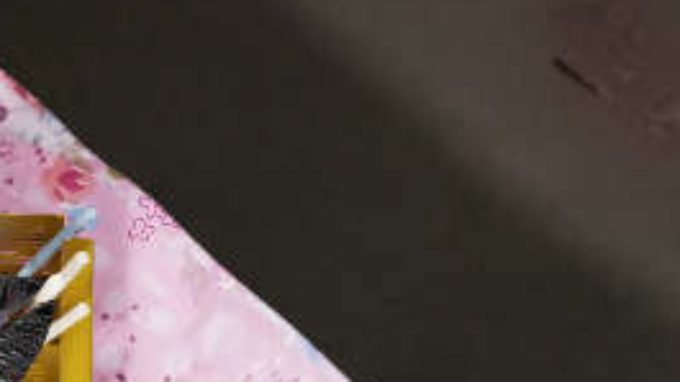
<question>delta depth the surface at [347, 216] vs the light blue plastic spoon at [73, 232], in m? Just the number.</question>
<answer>0.95</answer>
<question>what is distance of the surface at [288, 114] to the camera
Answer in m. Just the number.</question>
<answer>2.46</answer>
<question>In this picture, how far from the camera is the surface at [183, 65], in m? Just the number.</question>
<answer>2.46</answer>
